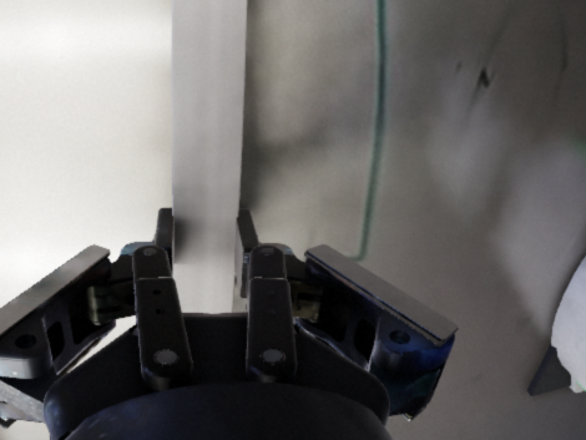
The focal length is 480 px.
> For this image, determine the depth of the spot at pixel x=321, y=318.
It's roughly 166 mm from the lens.
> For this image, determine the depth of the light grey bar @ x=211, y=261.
It's roughly 199 mm from the lens.
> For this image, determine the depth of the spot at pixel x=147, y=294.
It's roughly 127 mm from the lens.
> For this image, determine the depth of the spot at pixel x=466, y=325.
It's roughly 284 mm from the lens.
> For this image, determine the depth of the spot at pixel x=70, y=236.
It's roughly 207 mm from the lens.
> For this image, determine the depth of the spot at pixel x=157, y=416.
It's roughly 68 mm from the lens.
